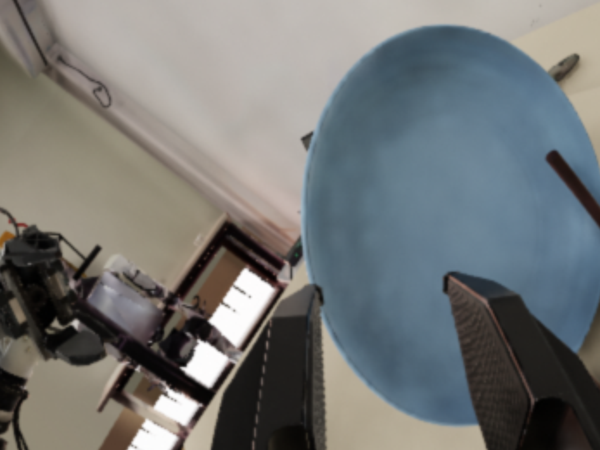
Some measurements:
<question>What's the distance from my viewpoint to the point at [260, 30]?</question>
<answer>The point at [260, 30] lies at roughly 1.05m from the camera.</answer>
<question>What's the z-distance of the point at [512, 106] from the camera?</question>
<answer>From where the picture was taken, the point at [512, 106] is about 0.23m away.</answer>
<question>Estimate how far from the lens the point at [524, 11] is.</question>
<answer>The z-distance from the camera to the point at [524, 11] is 0.56m.</answer>
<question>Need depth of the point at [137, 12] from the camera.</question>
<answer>The distance between the lens and the point at [137, 12] is 1.37m.</answer>
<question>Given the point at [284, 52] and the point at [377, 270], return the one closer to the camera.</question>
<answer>When the point at [284, 52] and the point at [377, 270] are compared by distance to the camera, the closer is the point at [377, 270].</answer>
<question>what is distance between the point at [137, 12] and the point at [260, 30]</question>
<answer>The 3D distance between the point at [137, 12] and the point at [260, 30] comes to 0.60m.</answer>
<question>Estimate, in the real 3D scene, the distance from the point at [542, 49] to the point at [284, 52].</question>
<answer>The point at [542, 49] and the point at [284, 52] sit about 0.71m from each other.</answer>
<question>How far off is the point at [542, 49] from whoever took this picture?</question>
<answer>The camera depth at the point at [542, 49] is 0.51m.</answer>
